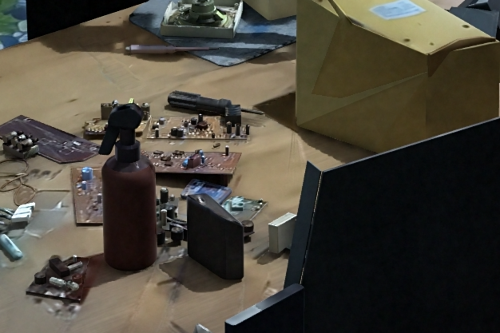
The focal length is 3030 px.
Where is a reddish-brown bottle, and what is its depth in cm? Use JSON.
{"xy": [127, 204], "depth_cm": 341.7}
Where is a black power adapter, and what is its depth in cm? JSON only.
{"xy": [225, 237], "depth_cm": 340.6}
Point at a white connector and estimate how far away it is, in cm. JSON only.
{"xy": [21, 214], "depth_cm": 355.9}
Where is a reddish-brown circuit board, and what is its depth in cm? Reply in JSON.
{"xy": [220, 164], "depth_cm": 364.7}
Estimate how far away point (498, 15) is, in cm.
385.2
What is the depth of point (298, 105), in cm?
377.1
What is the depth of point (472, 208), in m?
3.05
